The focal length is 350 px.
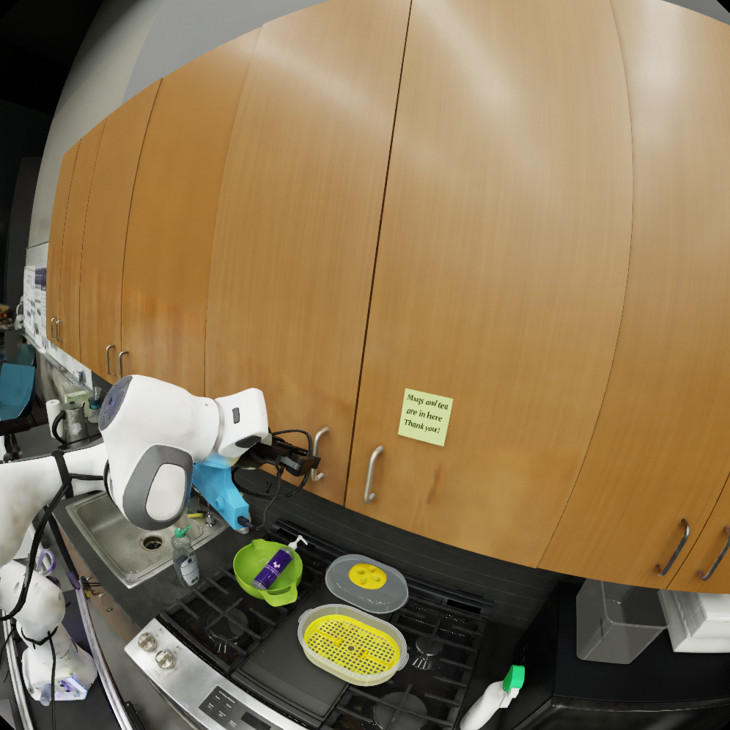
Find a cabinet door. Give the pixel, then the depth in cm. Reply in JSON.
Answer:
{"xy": [327, 158], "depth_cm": 52.8}

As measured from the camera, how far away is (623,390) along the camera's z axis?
0.389m

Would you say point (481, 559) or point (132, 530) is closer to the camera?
point (481, 559)

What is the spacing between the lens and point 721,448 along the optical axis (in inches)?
12.48

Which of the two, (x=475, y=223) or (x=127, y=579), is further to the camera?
(x=127, y=579)

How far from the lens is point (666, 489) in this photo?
366 mm

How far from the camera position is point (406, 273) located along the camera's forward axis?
50.3 cm

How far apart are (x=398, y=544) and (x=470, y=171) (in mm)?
947

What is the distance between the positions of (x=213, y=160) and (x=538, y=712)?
132.0 centimetres

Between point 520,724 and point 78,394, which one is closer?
point 520,724

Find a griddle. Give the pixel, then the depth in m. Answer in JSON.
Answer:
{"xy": [293, 678], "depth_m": 0.541}

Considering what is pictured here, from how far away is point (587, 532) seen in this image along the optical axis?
43.0 centimetres

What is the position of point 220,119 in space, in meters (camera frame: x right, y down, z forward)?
(-0.339, -0.576, 0.631)

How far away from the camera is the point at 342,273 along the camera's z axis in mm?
549

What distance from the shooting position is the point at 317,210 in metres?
0.551

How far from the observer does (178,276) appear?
2.441 ft

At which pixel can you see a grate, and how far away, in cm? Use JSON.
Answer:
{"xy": [243, 655], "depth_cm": 57.8}

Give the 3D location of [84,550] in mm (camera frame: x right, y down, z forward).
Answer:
(-955, 628, 795)

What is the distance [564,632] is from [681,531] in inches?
13.09

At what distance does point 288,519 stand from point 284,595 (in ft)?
1.351
